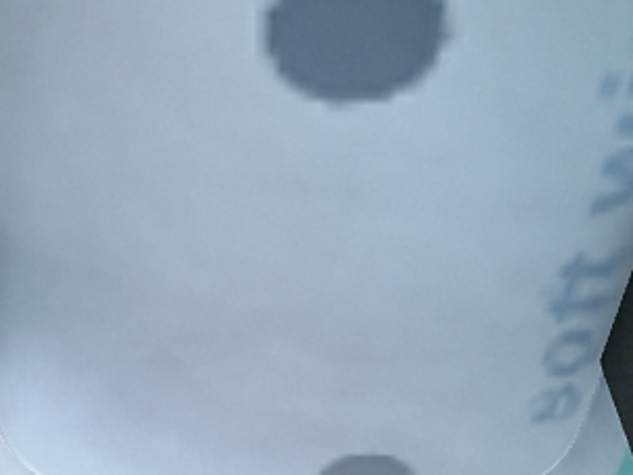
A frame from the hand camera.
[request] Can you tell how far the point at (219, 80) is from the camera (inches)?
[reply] 2.8 inches
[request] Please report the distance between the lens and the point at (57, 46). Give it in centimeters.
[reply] 6.7 centimeters
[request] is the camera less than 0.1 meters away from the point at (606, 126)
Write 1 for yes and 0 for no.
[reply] 1
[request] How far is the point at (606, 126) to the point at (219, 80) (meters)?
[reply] 0.031 meters
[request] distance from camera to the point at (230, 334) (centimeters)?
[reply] 9.0 centimeters
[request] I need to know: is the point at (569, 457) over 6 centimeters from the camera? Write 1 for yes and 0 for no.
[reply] 1
